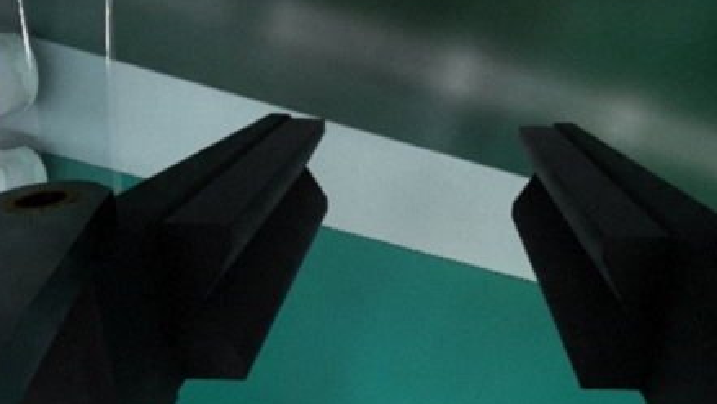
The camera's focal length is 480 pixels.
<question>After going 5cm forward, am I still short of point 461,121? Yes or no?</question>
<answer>Yes.</answer>
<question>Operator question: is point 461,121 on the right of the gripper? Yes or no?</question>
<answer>Yes.</answer>
